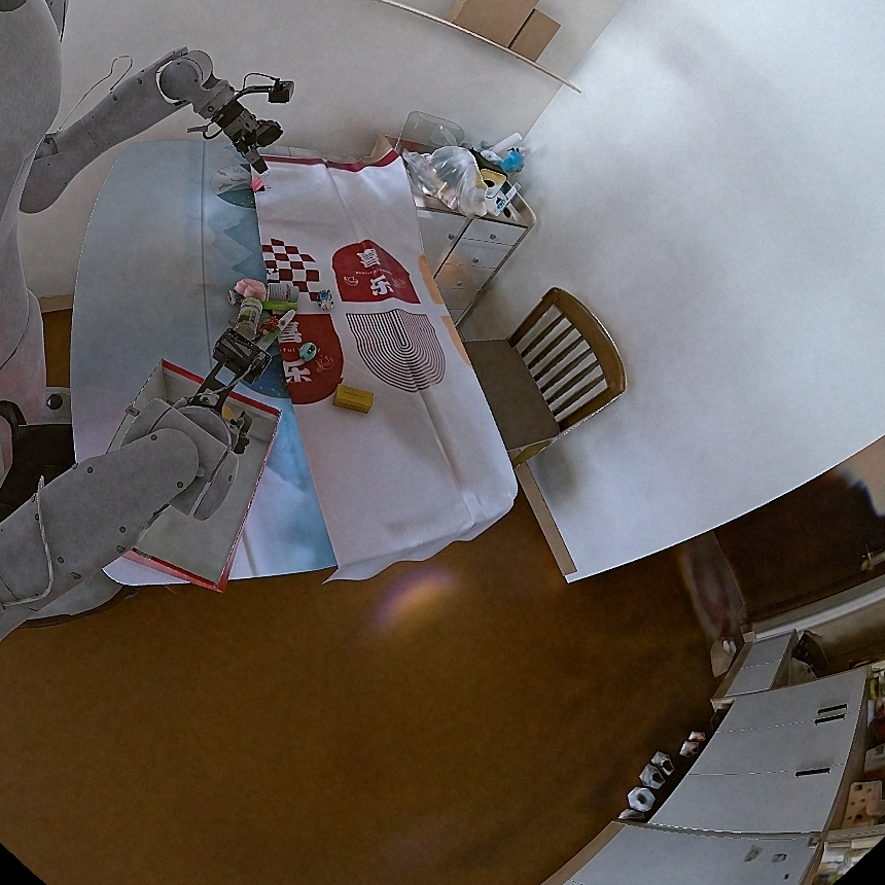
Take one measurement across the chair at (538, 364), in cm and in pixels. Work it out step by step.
Real span ≈ 43.4 cm
Endpoints: (516, 327), (576, 426)
Apparent span = √((576 − 516)² + (426 − 327)²) = 116 px
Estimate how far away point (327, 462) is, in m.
0.699
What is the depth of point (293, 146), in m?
1.193
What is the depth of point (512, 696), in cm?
130.9
